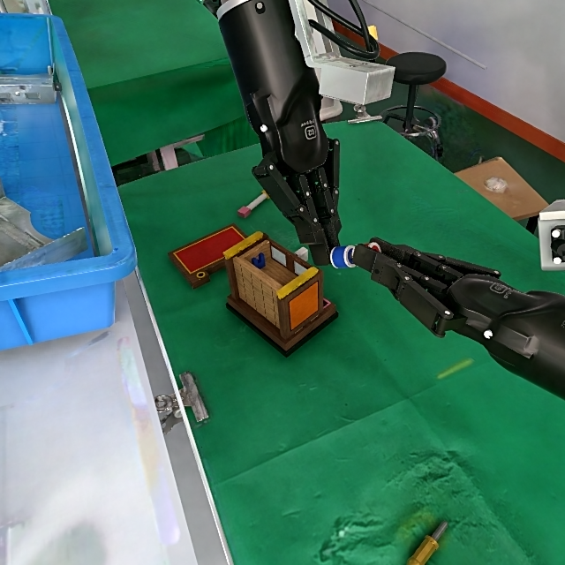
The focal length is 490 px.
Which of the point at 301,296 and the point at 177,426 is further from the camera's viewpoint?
the point at 177,426

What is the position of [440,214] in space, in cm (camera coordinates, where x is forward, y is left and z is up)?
(83.8, -26.7, 11.5)

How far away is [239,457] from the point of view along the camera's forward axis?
1.811 ft

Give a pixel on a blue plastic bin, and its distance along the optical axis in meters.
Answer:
(26, 295), 0.278 meters

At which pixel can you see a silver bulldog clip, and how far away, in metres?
(190,394), 0.612 metres

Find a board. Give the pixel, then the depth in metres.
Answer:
(208,255), 0.780 metres

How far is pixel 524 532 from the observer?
0.48 m

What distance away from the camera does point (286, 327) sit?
2.028 feet

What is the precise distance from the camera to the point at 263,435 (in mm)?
569

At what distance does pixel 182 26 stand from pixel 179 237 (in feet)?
4.26

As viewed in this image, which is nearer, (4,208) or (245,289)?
(4,208)

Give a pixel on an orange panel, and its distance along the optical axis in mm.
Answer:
(305, 288), 604 mm

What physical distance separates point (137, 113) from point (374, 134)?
0.83m

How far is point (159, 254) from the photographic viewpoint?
31.99 inches

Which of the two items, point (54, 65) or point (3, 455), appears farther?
point (54, 65)

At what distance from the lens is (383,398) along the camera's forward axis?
0.59 m

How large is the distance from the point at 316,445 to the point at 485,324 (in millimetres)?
258

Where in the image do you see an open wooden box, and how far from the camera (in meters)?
[265, 259], 0.677 meters

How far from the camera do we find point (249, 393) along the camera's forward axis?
61.1 centimetres

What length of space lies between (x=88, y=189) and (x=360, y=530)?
414mm

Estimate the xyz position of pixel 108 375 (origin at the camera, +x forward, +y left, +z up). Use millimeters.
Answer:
(326, 115, -61)

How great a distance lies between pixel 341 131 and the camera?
3.504 ft
